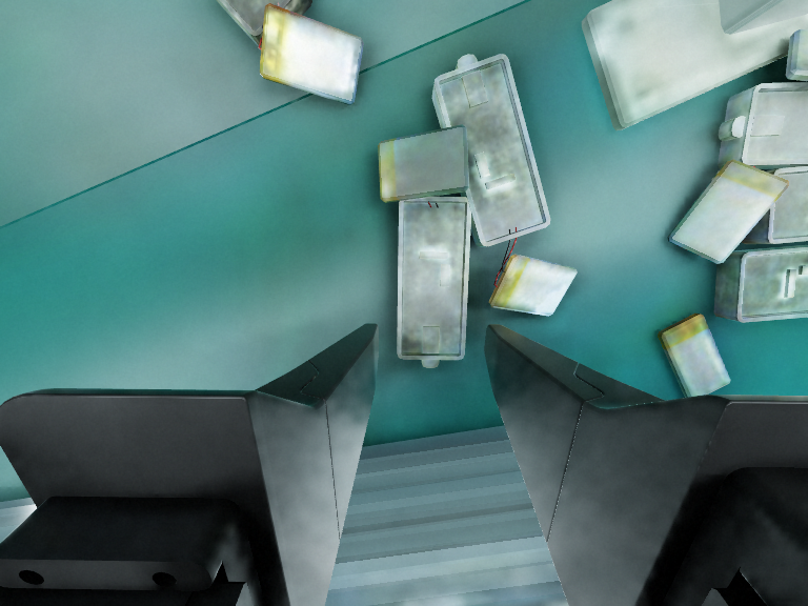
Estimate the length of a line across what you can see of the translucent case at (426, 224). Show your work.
Real span ≈ 8.3 cm
Edges: (422, 132), (433, 368)
Span in pixels = sqrt((433 - 422)^2 + (368 - 132)^2) = 236 px
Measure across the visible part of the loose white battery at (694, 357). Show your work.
Real span ≈ 3.2 cm
Edges: (678, 321), (710, 392)
Span in pixels = sqrt((710 - 678)^2 + (392 - 321)^2) = 78 px
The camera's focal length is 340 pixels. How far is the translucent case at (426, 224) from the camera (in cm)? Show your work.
Distance = focal length * real span / span in pixels = 340 * 8.3 / 236 = 12.0 cm
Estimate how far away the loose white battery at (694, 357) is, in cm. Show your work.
Distance = focal length * real span / span in pixels = 340 * 3.2 / 78 = 13.9 cm
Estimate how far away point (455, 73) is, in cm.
11.1
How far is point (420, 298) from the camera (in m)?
0.125
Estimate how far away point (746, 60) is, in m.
0.116
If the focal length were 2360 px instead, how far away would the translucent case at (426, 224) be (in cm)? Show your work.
Distance = focal length * real span / span in pixels = 2360 * 8.3 / 236 = 83.0 cm
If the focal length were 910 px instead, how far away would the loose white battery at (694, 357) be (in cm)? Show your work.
Distance = focal length * real span / span in pixels = 910 * 3.2 / 78 = 37.3 cm
